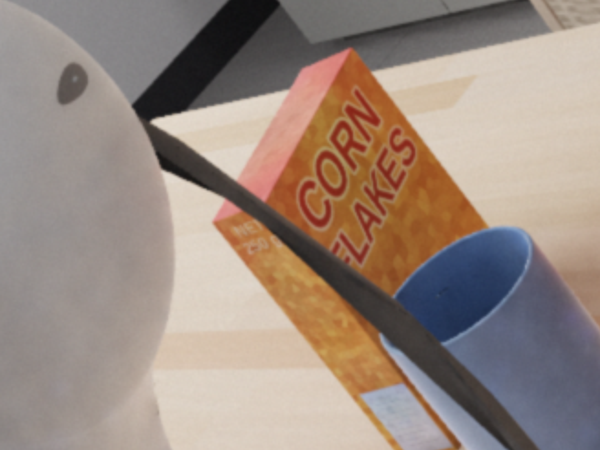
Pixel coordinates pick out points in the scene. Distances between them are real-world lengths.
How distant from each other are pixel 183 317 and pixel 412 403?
36.0cm

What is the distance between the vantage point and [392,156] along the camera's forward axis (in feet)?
2.970

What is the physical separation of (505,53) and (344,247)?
0.396 metres

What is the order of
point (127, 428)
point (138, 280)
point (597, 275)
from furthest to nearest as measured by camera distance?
point (597, 275), point (127, 428), point (138, 280)

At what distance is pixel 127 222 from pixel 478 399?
0.125m

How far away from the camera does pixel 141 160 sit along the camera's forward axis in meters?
0.371

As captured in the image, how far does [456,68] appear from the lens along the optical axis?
1247mm

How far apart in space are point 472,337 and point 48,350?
1.394 ft

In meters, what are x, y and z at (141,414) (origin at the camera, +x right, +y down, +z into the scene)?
(-0.034, 0.041, 0.400)

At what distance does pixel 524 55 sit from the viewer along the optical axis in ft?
3.915

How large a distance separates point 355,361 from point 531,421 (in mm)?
121

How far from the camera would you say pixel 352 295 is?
0.442 metres

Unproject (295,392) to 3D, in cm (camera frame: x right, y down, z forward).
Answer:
(-0.3, 9.3, 103.1)

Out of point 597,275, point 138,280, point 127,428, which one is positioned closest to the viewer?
point 138,280

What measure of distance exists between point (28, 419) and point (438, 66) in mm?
945

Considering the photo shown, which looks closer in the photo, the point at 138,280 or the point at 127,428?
the point at 138,280

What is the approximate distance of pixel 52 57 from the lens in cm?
36.2

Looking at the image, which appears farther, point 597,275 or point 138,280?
point 597,275

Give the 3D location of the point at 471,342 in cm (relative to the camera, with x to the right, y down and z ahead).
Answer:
(7.0, 4.8, 75.3)

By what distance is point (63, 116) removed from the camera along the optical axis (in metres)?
0.352

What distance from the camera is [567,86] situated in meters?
1.117

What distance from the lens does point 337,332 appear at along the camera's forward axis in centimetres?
85.8

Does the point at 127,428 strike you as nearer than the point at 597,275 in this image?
Yes
